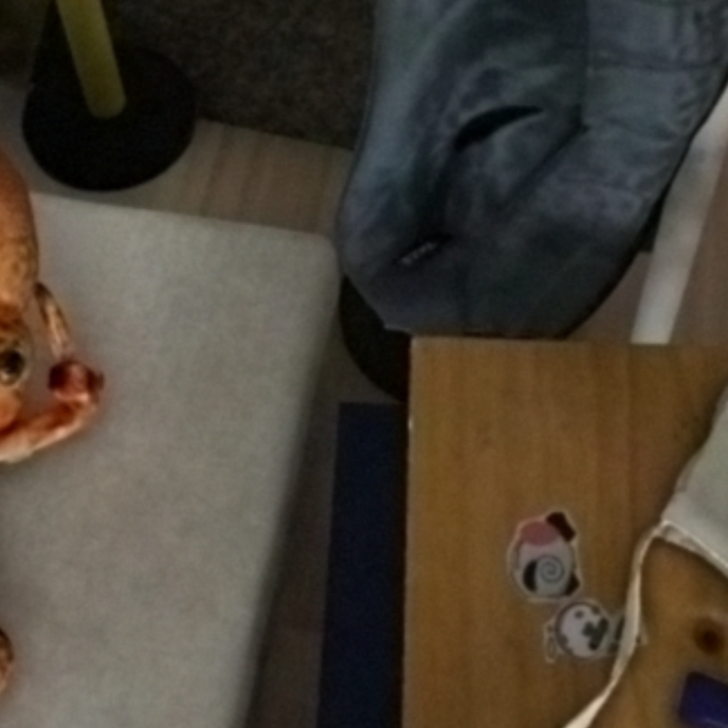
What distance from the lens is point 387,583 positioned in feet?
4.546

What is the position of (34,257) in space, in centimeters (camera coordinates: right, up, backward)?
(-35.3, 11.4, -136.3)

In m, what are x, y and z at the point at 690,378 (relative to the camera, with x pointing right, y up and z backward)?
(0.223, -0.008, -0.902)

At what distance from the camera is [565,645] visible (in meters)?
0.824

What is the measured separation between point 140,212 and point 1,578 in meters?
0.477

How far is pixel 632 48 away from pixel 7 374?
78.1 cm

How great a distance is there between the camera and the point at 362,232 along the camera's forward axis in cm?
105.0

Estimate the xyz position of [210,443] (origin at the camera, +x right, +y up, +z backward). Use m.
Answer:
(-0.172, -0.086, -1.452)

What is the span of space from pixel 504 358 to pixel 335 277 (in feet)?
2.340

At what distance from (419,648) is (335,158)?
1412 mm

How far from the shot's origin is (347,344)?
1958mm

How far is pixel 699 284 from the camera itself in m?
2.020

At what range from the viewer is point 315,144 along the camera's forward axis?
214.9 centimetres

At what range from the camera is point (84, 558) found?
1.393 m

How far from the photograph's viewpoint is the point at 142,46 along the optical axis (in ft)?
7.353

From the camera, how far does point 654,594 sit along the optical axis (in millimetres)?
837
